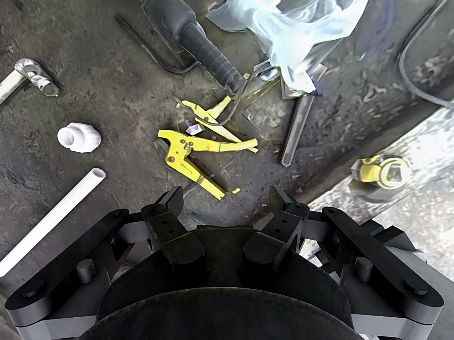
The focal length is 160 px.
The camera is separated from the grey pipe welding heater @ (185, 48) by 0.267 m.
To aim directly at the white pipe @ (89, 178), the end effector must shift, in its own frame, down.
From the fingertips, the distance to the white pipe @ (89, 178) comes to 0.401 m.
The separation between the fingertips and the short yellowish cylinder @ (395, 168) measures 0.327 m.
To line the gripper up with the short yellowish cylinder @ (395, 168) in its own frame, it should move 0.299 m to the right and 0.011 m down.
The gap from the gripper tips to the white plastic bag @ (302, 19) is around 0.333 m.
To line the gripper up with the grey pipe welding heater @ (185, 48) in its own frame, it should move 0.068 m to the left and 0.185 m up.
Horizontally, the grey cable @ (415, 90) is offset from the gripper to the right.
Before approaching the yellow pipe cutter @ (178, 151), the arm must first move 0.111 m to the left and 0.005 m up.
